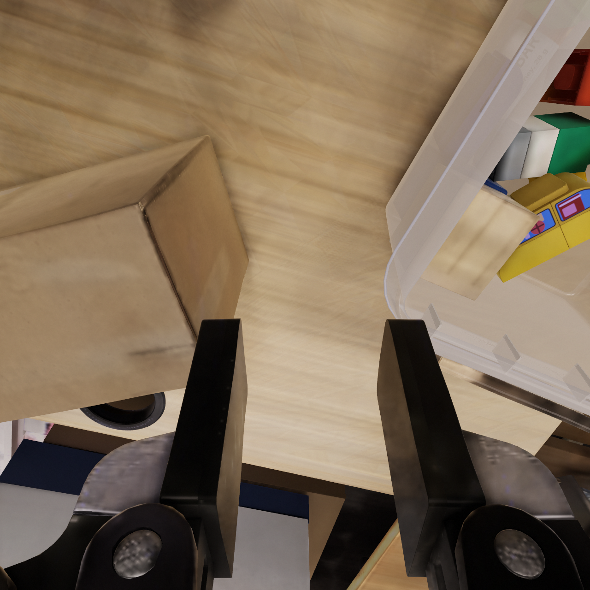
(1) How far does the hand need to go straight ahead to be even with the surface at (437, 14)? Report lengths in cm.
Solution: About 28.5 centimeters, forward only.
(2) left/right distance from the fingertips to the surface at (437, 14)
Report lengths in cm.
Solution: Something like 9.0 centimeters to the right.
(3) To get my fingers lined up with the surface at (20, 395), which way and how far do I move sideways? Report lengths in cm.
Solution: It comes to 15.8 centimeters to the left.
(4) What's the distance to the surface at (20, 395) from the camera position? Report lengths in cm.
Solution: Depth: 25.9 centimeters.
(5) Where does the surface at (280, 214) sit, left or right, with respect to the gripper?
Solution: That's left.
(6) Tell me how much farther the gripper must advance to line up with the surface at (280, 214). Report lengths in cm.
Solution: 27.1 centimeters ahead.
